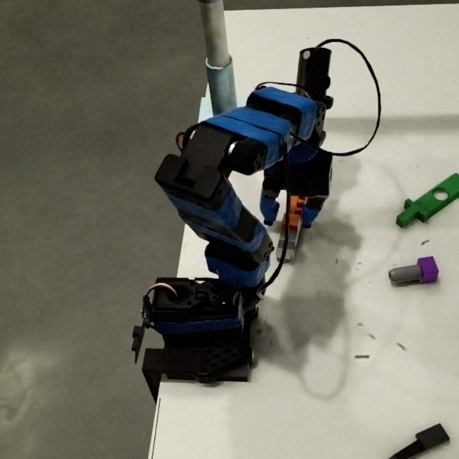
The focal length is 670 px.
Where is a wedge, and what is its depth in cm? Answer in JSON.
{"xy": [425, 439], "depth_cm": 58.5}
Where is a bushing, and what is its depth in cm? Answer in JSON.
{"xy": [424, 267], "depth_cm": 68.0}
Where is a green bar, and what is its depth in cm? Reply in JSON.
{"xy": [423, 208], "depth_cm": 74.6}
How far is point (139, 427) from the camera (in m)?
1.40
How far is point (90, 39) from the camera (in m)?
2.29
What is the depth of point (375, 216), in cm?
75.3
